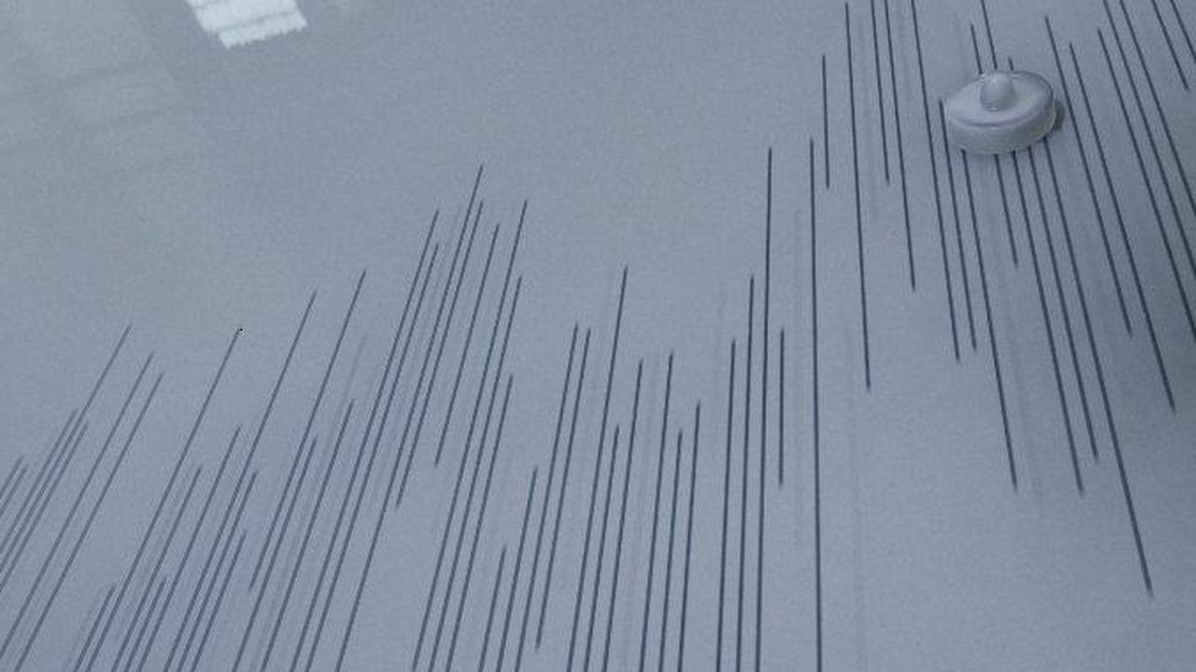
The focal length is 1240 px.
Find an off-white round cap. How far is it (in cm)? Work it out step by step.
Position in the image: (979, 117)
Opposite edges: (995, 70), (1004, 151)
Size in pixels = sqrt((1004 - 995)**2 + (151 - 70)**2) = 81 px
Actual size ~ 2.3 cm
Depth = focal length * actual size / size in pixels = 1240 * 2.3 / 81 = 35.2 cm
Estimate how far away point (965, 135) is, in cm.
35.8
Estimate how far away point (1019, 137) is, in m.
0.351
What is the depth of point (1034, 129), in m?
0.351
